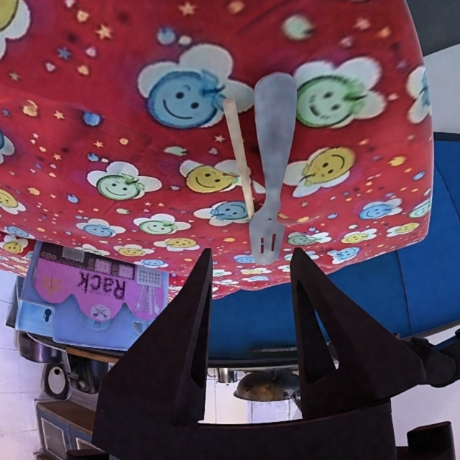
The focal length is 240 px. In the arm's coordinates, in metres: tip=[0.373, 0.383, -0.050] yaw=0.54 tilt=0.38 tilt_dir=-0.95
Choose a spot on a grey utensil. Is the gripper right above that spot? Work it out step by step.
Grey utensil: pixel (275, 146)
Going straight down, the gripper lands at: (247, 189)
Offset right in the image ≈ 0.009 m
Offset up in the image ≈ 0.038 m
Image right, in the arm's axes = (cos(yaw), sin(yaw)) = (cos(0.54), sin(0.54)) = (0.858, 0.514)
Image up, in the arm's axes = (-sin(yaw), cos(yaw)) = (-0.514, 0.858)
Move = offset right × image right + offset up × image up = 0.009 × (0.858, 0.514) + 0.038 × (-0.514, 0.858) = (-0.012, 0.037) m
Target = tip + move = (0.373, 0.383) + (-0.012, 0.037) = (0.361, 0.420) m
Length of the move = √((-0.012)² + 0.037²) = 0.039 m
Lined up (within 0.02 m)? 0.039 ≥ 0.02, so no
